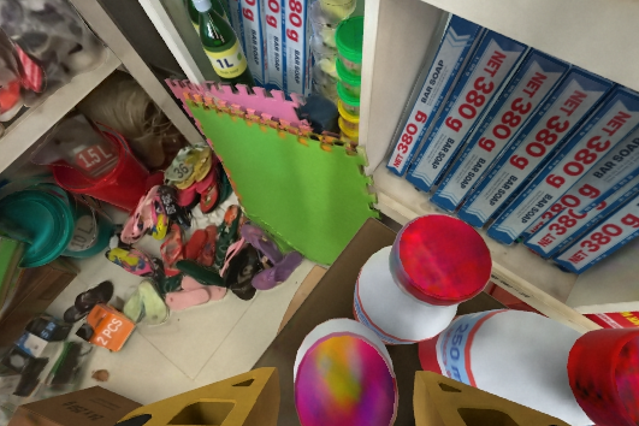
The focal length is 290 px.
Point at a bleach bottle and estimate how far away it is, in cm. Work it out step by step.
Location: (336, 373)
Edge pixels: (293, 388), (396, 388)
Size in pixels = 396 - 293 = 103 px
Actual size ≈ 2.6 cm
Depth = focal length · actual size / size in pixels = 290 · 2.6 / 103 = 7.3 cm
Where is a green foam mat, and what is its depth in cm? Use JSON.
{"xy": [313, 209], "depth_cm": 87.0}
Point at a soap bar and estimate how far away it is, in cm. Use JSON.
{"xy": [413, 130], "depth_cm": 63.7}
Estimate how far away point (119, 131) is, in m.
1.08
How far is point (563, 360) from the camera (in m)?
0.08
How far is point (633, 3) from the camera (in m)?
0.19
